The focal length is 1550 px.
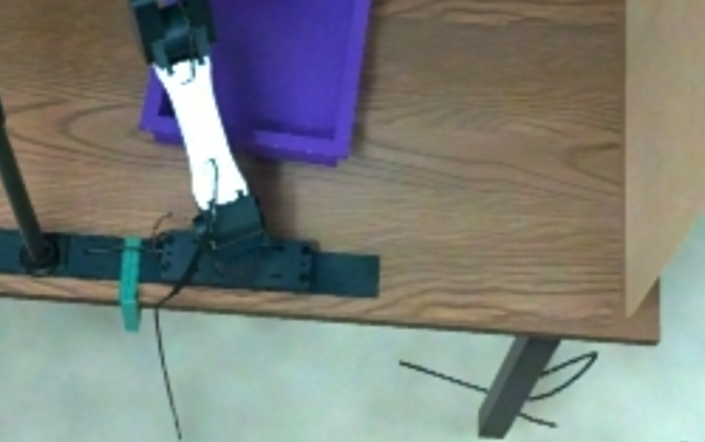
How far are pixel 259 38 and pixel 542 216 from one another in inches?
19.39

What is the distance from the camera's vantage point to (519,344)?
2372 millimetres

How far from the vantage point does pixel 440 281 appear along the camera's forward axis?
7.089 feet

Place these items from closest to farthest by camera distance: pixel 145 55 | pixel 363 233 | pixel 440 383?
pixel 145 55 < pixel 363 233 < pixel 440 383

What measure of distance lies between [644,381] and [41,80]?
1.29m

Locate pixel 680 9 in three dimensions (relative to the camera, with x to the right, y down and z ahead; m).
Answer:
(0.422, -0.272, 1.962)

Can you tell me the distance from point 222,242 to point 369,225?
26.4cm

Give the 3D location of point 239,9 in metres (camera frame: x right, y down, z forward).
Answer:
(-0.167, -0.313, 2.299)

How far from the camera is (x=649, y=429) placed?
286.1 cm

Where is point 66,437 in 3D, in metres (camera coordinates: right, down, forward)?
(-0.508, 0.386, 2.804)

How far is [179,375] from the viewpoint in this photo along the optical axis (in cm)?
285.6

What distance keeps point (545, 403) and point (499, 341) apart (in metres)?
0.14

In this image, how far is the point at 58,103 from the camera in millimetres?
2232

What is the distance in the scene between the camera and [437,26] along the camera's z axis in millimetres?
2311

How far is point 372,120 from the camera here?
224.8cm

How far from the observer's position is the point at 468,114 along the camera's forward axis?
7.413 ft

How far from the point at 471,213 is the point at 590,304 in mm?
212

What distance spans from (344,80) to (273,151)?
14.1cm

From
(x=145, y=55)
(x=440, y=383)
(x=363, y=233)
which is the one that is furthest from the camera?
(x=440, y=383)

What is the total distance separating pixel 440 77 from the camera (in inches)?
89.75

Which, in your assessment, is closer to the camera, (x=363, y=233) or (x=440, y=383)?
(x=363, y=233)

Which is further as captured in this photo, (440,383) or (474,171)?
(440,383)
